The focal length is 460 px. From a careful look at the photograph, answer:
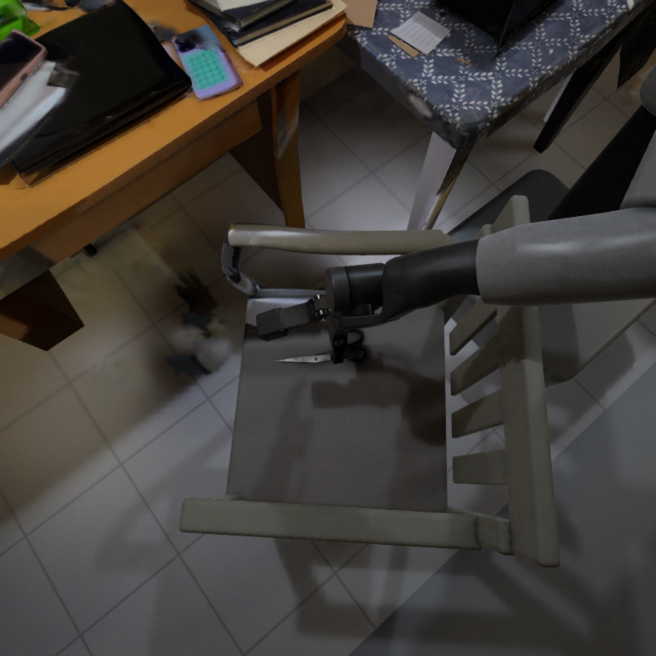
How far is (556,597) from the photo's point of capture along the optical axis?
126.0 cm

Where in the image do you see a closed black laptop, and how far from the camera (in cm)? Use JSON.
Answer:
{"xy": [121, 54], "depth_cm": 79.3}

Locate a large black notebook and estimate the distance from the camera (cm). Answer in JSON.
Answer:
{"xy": [238, 33], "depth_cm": 80.0}

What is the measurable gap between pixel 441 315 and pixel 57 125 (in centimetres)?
78.2

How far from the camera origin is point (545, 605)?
1.25m

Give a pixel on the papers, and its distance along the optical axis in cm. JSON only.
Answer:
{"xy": [34, 100], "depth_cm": 75.1}

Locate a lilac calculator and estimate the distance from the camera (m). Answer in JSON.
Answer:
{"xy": [201, 55], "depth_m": 0.815}

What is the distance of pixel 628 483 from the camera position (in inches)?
53.23

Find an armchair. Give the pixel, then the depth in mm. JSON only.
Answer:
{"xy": [359, 468], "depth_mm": 897}

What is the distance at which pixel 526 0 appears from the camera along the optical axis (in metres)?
0.88

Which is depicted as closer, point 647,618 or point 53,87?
point 53,87

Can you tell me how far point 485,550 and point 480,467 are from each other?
2.347ft

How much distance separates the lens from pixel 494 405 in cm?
68.8

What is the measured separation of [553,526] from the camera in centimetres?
52.0

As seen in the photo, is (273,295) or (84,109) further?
(273,295)

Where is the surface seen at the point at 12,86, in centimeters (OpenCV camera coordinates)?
(-51.2, -39.1, 74.8)

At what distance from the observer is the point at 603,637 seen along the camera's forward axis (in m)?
1.23

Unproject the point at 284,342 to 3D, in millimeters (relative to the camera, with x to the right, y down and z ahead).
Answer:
(-91, 30, 974)

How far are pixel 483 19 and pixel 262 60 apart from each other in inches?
18.05

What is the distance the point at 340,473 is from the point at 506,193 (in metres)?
0.97

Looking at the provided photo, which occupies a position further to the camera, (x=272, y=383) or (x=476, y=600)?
(x=476, y=600)

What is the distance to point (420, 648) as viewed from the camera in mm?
1221
